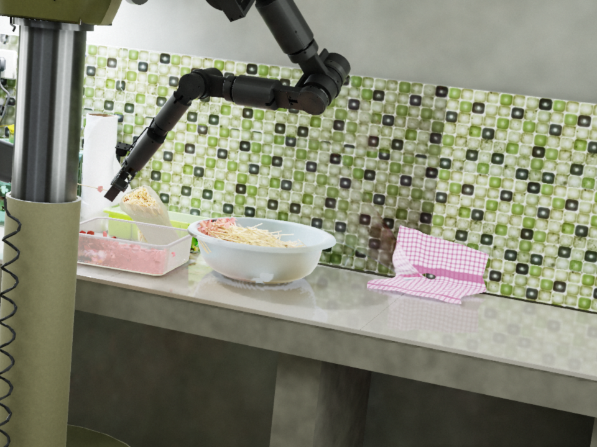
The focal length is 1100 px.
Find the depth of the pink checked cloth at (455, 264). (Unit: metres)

2.71 m

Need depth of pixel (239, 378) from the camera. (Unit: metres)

2.97 m

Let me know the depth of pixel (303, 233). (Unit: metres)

2.77 m

